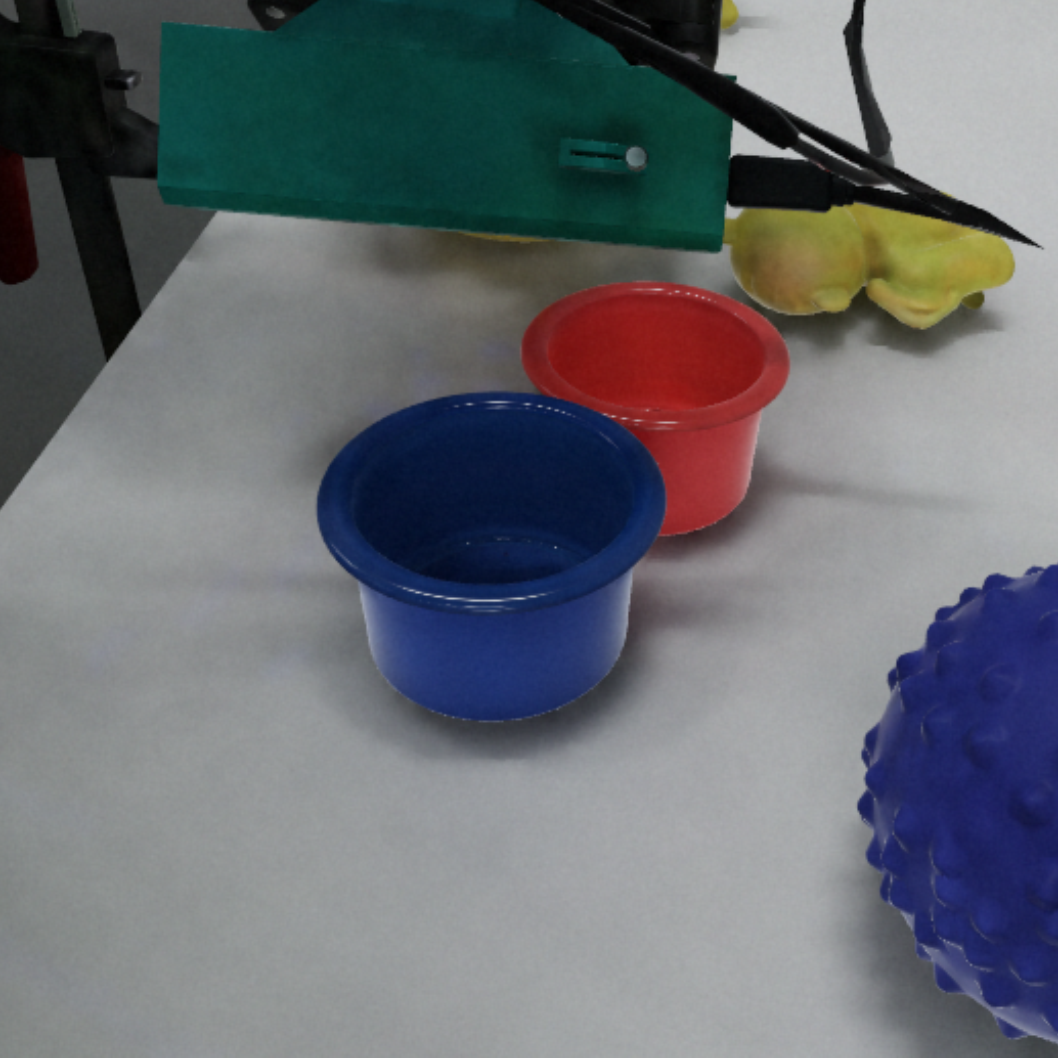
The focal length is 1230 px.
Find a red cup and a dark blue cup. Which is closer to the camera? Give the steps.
Red cup: at (690, 375), depth ≈ 35.8 cm
Dark blue cup: at (571, 502), depth ≈ 30.5 cm
Compare the depths: 30.5 < 35.8
Closer to the camera: dark blue cup
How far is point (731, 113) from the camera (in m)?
0.224
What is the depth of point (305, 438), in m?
0.350
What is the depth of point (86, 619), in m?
0.289
